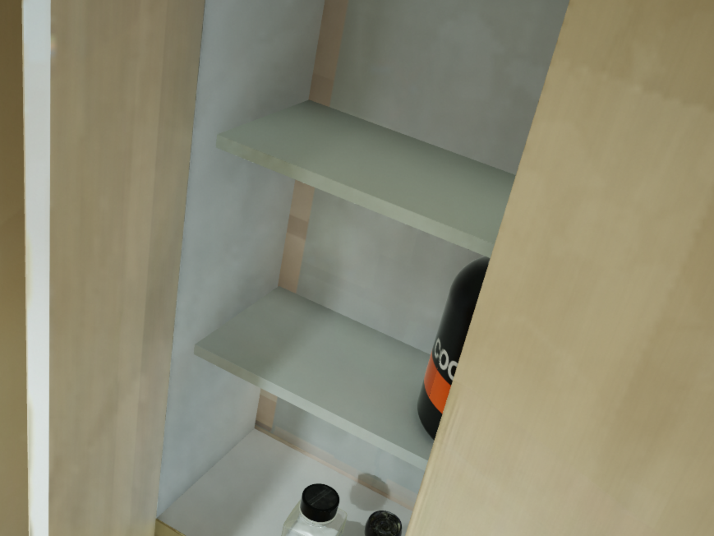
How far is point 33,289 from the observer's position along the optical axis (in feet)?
2.008

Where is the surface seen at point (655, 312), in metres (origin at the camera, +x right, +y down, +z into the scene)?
(0.283, 0.042, 0.774)

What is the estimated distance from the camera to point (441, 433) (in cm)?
94.5

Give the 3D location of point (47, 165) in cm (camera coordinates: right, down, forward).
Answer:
(-21.1, -7.0, 56.3)

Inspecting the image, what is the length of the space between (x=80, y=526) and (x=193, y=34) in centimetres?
52.6

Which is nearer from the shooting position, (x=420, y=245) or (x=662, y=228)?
(x=662, y=228)

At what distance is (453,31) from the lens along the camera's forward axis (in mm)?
1072

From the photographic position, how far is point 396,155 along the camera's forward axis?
108.0cm

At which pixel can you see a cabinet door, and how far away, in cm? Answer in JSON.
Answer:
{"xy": [90, 160], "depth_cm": 64.2}

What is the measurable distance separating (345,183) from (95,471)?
42.0cm

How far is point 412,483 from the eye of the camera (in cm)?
138.6

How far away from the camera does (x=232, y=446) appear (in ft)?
4.774

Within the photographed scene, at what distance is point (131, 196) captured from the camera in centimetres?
77.6

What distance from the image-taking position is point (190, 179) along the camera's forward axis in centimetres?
101.3

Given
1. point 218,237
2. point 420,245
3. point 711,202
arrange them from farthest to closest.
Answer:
1. point 420,245
2. point 218,237
3. point 711,202

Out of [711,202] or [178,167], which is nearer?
[711,202]

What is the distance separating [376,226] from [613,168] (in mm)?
531

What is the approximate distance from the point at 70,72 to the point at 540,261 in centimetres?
46.8
